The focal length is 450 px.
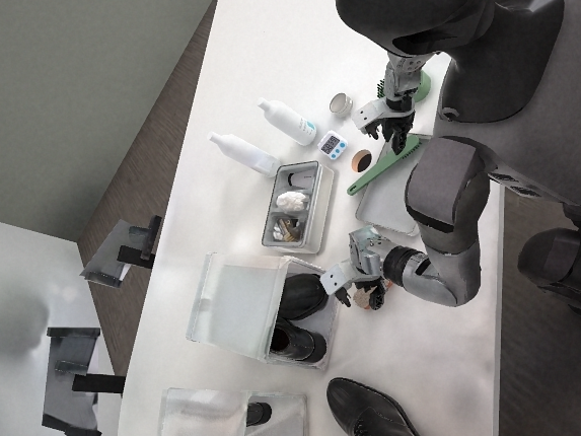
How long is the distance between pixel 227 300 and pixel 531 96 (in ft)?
2.392

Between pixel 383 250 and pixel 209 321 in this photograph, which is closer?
pixel 383 250

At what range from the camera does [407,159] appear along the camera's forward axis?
991 mm

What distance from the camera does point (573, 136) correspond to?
0.487 meters

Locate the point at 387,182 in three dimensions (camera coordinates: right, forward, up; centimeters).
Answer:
(21.7, 100.8, 8.0)

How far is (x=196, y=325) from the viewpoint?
103.9 cm

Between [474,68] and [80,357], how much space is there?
5.432ft

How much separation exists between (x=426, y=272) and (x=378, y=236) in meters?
0.139

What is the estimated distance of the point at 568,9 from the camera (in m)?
0.449

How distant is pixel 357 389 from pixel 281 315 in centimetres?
26.3

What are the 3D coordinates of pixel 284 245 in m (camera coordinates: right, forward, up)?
(-0.015, 1.084, -0.067)

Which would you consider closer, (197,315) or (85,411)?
(197,315)

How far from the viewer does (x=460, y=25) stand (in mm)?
439

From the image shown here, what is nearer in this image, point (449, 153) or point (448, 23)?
point (448, 23)

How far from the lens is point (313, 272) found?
101.9 cm

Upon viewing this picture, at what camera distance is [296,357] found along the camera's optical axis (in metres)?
0.947

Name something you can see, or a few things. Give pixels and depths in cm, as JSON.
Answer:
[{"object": "grey compartment tray", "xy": [313, 215], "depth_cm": 107.5}, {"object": "white box", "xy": [243, 283], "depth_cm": 97.0}, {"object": "black leather shoe", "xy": [370, 414], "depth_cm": 78.5}]

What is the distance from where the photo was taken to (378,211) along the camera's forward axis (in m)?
1.001
